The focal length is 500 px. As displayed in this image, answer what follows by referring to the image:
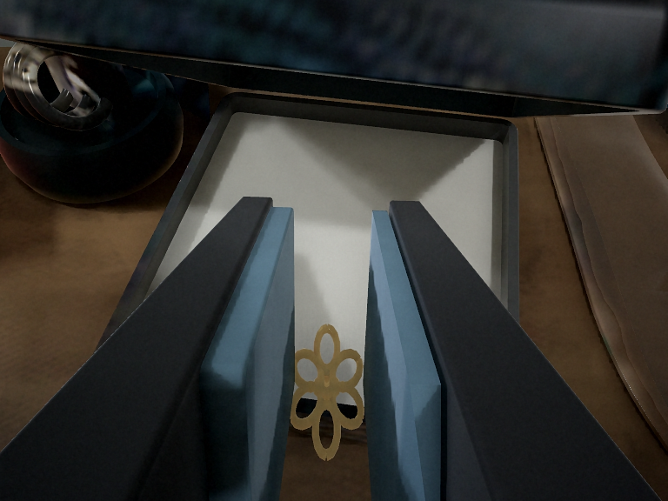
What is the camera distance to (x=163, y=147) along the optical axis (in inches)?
5.24

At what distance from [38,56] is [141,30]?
0.252ft

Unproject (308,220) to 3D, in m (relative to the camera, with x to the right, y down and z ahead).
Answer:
(-0.006, -0.007, 0.119)

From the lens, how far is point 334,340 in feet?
0.262

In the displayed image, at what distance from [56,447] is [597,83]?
0.057 metres

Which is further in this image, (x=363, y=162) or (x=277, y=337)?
(x=363, y=162)

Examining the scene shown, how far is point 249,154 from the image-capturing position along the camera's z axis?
132 mm

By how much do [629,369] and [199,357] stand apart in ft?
0.357

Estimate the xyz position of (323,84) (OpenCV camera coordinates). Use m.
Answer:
(-0.003, -0.045, 0.134)

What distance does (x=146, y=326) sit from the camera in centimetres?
3.5

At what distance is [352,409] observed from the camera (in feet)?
0.291

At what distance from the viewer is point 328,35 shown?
54 millimetres

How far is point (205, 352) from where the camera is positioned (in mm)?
34

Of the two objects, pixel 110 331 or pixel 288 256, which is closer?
pixel 288 256

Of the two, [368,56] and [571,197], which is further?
[571,197]

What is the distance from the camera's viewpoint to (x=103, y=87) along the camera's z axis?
12.3 centimetres

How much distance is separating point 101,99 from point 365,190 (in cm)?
7.0
